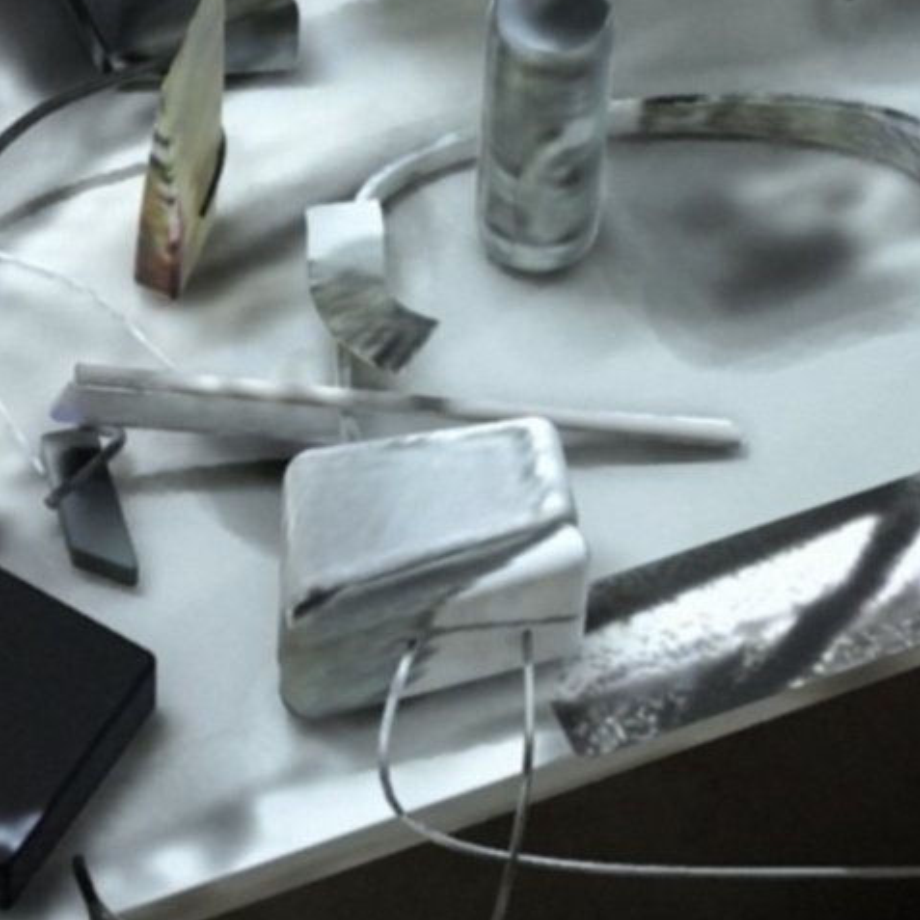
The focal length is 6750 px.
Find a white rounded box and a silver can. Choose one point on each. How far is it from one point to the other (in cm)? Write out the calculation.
White rounded box: at (467, 481), depth ≈ 264.2 cm
Silver can: at (527, 203), depth ≈ 275.2 cm
Difference in the image plane ≈ 11.1 cm
Depth difference = 275.2 - 264.2 = 11.0 cm
Distance = sqrt(difference in the image plane^2 + depth difference^2) = sqrt(11.1^2 + 11.0^2) = 15.6 cm
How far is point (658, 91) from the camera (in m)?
2.855
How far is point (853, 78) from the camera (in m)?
2.865
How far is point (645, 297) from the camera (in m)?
2.793
